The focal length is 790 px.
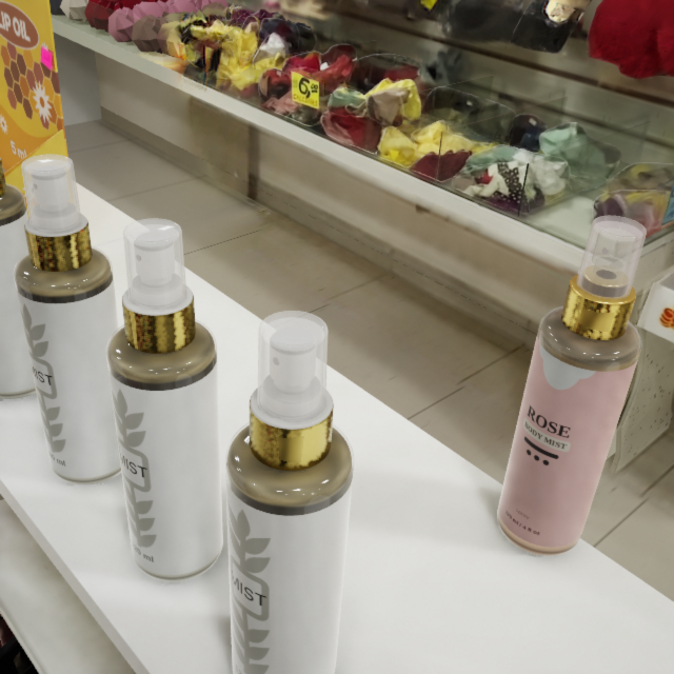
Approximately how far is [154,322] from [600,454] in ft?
0.65

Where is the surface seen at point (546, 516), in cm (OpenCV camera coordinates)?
(9.6, 8.2, 36.4)

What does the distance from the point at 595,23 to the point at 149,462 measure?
1715 mm

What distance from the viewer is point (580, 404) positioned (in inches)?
12.92

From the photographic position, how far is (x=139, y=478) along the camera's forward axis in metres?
0.32

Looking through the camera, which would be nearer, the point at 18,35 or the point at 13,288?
the point at 13,288

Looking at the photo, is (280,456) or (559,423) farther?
(559,423)

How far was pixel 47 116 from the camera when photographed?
1.930 ft

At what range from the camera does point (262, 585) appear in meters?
0.27

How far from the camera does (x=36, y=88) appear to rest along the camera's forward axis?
0.59m

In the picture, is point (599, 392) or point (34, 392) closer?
point (599, 392)

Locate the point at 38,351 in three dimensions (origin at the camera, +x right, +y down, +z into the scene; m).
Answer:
(-0.135, 0.006, 0.359)

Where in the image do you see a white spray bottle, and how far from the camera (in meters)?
(75,410), 0.374 meters

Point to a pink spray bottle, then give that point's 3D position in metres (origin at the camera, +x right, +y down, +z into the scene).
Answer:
(602, 357), at (0.106, 0.008, 0.316)

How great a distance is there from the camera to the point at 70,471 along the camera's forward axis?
396mm

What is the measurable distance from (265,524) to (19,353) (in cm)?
25.2

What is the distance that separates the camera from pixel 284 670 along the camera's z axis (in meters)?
0.29

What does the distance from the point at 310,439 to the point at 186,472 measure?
0.10 m

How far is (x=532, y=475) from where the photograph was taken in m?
0.36
